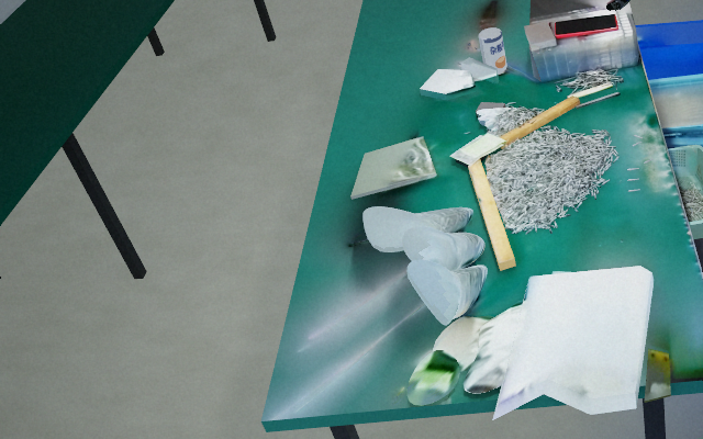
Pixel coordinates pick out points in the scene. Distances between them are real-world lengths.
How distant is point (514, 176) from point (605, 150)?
0.756ft

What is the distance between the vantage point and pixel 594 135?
2188 mm

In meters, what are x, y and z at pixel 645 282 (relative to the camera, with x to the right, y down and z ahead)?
(0.587, 0.126, 1.748)

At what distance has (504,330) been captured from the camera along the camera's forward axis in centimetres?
174.6

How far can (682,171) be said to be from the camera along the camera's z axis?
2213 mm

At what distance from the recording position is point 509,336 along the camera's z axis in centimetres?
173.2

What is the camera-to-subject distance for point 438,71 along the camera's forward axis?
2.587 metres

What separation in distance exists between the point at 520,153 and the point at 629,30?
1.635 ft

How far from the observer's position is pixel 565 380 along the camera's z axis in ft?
5.287

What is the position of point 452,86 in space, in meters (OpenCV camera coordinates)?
(0.288, -0.382, 2.506)

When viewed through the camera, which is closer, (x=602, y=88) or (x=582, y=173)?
(x=582, y=173)

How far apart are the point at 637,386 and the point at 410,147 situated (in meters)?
0.980

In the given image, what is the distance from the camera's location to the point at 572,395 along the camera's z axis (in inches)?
62.49

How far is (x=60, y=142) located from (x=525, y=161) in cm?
161.6

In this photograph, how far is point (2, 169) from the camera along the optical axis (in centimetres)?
284.7

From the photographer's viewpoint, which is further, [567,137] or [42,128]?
[42,128]

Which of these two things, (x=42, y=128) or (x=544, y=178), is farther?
(x=42, y=128)
